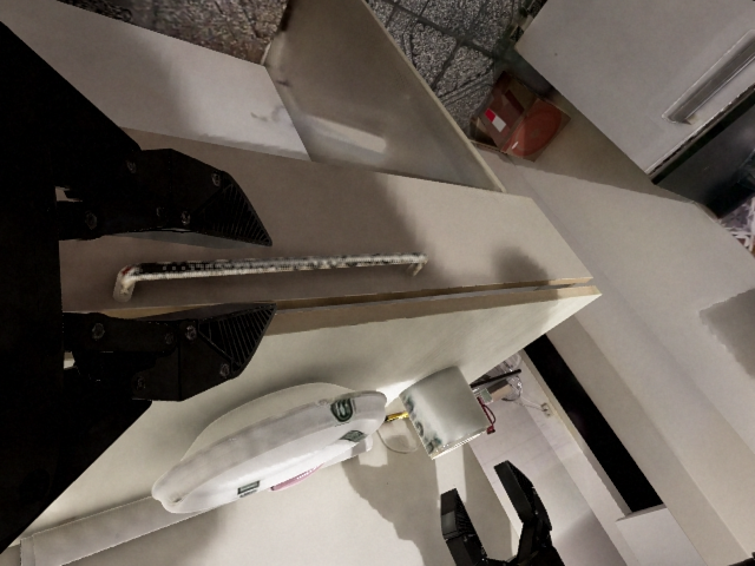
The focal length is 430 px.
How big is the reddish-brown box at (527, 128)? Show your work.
True size ≈ 32.9 cm
Opposite edges: (487, 100), (549, 144)
Size in the image = √((549 − 487)² + (144 − 100)²) = 76 px
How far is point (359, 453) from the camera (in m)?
0.638
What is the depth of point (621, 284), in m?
1.715
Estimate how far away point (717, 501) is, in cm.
112.8
